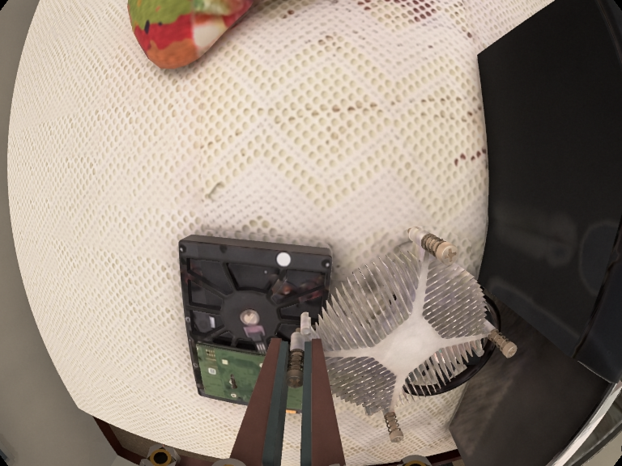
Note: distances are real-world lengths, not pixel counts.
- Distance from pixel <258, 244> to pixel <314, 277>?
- 4.1 centimetres
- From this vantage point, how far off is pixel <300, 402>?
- 18.1 centimetres
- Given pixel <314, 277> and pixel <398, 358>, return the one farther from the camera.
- pixel <314, 277>
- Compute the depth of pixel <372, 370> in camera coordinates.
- 11.5 centimetres
